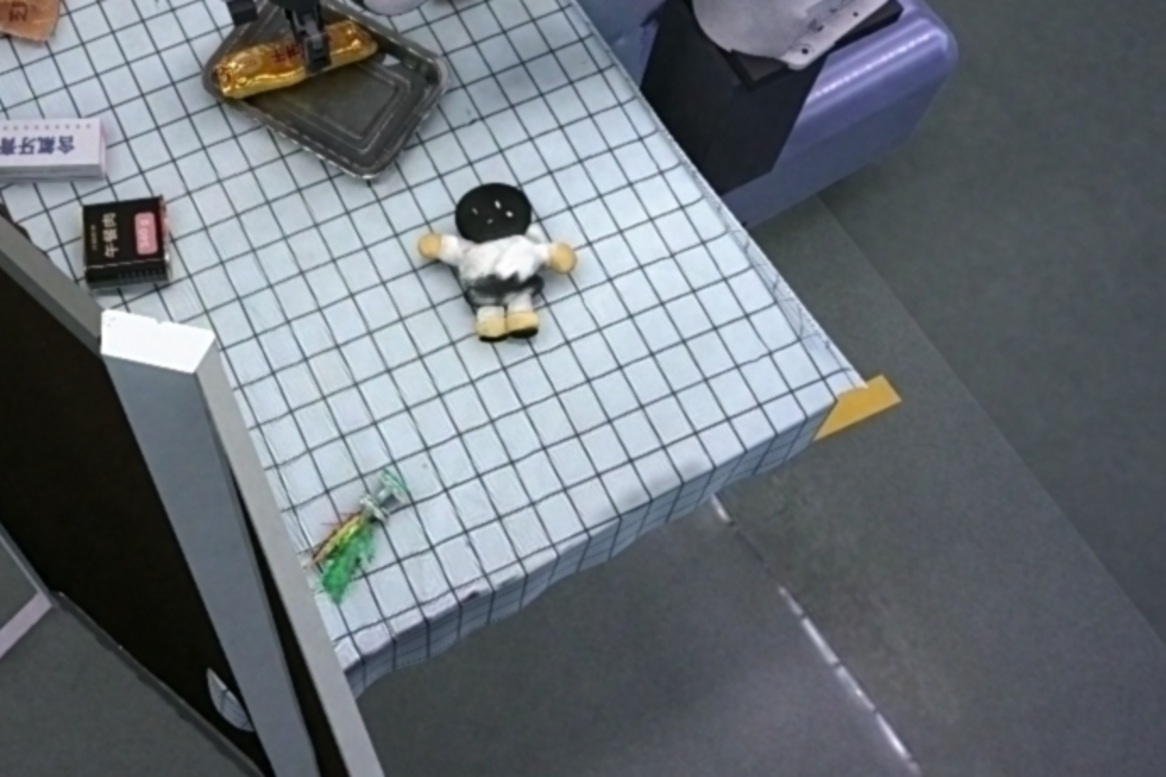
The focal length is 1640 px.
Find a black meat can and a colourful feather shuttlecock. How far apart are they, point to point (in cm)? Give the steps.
Black meat can: pixel (136, 227), depth: about 171.3 cm
Colourful feather shuttlecock: pixel (349, 556), depth: about 160.1 cm
Gap across the image: about 39.2 cm
Depth gap = 171.3 - 160.1 = 11.2 cm
Total distance = sqrt(gap across the image^2 + depth gap^2) = sqrt(39.2^2 + 11.2^2) = 40.8 cm
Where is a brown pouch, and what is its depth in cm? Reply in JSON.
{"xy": [24, 12], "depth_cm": 187.0}
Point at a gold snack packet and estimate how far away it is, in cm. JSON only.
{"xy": [275, 71], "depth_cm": 179.6}
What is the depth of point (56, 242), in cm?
175.8
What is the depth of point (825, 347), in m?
1.72
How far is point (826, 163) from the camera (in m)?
2.35
